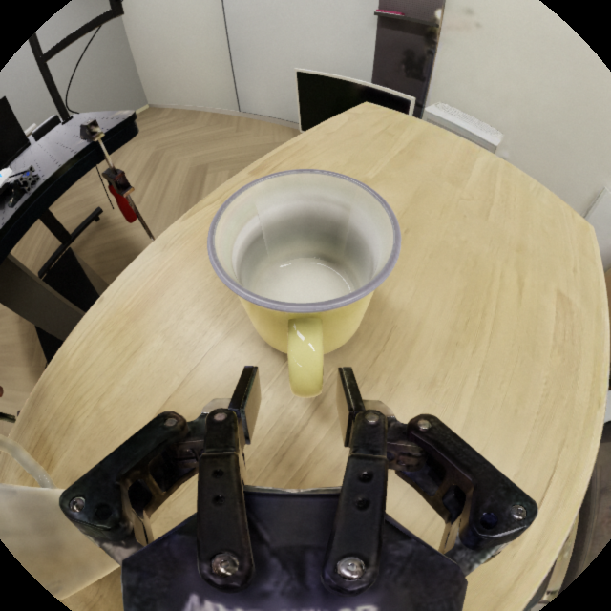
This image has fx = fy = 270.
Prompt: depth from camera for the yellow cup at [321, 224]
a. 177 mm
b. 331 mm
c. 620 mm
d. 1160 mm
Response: a

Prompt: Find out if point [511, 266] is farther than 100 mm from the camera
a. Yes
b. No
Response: a

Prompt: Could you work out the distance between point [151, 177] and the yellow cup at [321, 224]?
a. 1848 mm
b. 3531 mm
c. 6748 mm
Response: a

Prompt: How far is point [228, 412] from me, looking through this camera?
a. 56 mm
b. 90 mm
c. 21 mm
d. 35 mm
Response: b

